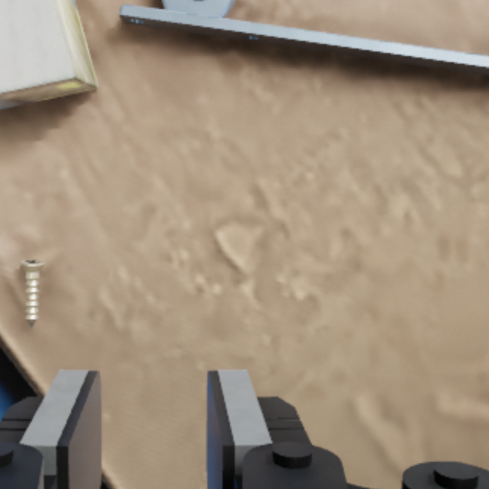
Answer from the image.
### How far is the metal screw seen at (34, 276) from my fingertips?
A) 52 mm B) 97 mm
B

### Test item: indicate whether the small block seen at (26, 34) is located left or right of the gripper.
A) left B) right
A

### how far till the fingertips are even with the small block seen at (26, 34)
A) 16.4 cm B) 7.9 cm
B

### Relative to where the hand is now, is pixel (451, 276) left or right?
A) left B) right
B

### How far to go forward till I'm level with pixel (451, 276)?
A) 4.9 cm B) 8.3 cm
B

